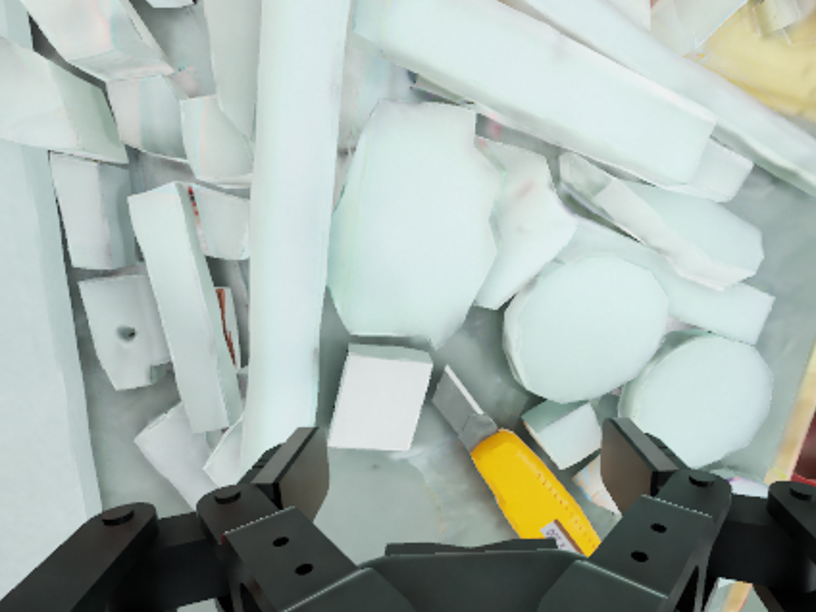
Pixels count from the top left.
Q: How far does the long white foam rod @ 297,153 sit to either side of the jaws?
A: Left 52 mm
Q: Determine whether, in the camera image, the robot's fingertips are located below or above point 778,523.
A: Above
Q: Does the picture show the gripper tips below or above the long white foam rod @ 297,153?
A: Below
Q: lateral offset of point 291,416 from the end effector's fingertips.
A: Left 67 mm
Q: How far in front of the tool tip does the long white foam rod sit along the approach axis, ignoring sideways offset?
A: 23 mm
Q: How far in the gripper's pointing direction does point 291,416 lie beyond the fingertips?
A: 34 mm
